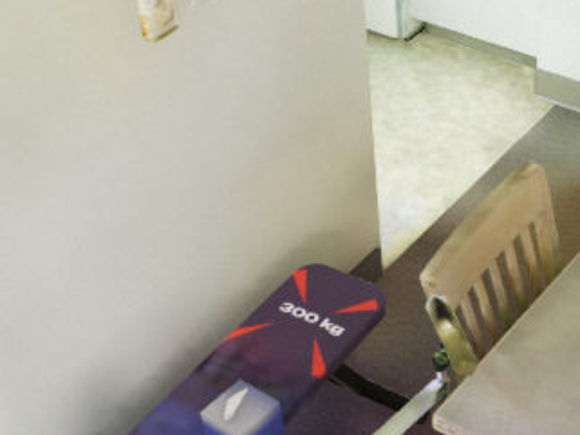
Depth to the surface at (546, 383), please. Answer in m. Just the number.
2.20
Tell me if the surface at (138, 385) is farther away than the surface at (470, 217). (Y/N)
Y.
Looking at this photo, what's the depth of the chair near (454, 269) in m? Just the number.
2.30
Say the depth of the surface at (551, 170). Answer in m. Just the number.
3.92
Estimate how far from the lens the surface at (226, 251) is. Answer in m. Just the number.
2.96
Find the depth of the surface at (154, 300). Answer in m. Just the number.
2.80
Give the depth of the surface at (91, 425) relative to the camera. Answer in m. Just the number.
2.78
